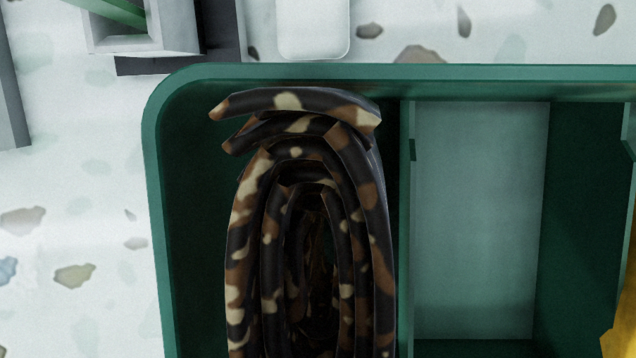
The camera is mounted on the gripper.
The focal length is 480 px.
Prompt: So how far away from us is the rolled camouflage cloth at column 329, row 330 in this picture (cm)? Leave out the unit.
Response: 12.8

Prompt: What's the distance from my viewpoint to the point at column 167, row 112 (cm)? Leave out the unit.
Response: 11.3

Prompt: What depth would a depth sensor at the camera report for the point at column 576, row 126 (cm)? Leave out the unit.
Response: 15.5

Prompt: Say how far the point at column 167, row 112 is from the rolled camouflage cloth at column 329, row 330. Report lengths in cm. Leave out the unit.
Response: 6.8

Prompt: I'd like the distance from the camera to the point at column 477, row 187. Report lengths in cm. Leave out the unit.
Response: 18.9

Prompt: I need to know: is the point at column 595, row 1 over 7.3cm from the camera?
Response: yes

